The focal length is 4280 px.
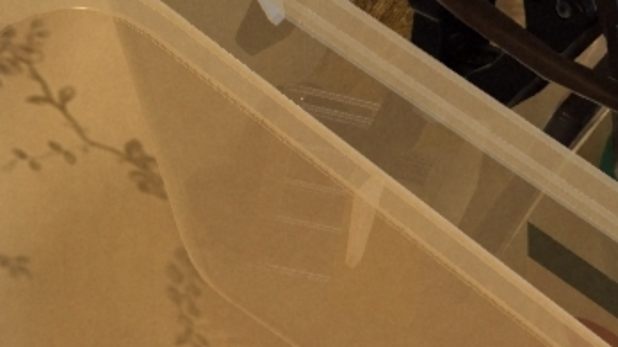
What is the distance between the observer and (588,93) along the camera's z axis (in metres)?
1.051

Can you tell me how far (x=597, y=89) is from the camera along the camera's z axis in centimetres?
105.0

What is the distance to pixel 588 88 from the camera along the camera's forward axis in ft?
3.448

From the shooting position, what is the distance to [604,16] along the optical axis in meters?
1.106

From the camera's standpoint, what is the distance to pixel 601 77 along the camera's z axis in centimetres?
105.3

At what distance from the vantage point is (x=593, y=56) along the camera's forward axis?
1.298m

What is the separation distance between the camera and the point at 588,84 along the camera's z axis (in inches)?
41.38

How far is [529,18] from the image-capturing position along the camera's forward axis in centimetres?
121.4

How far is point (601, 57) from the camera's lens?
50.01 inches
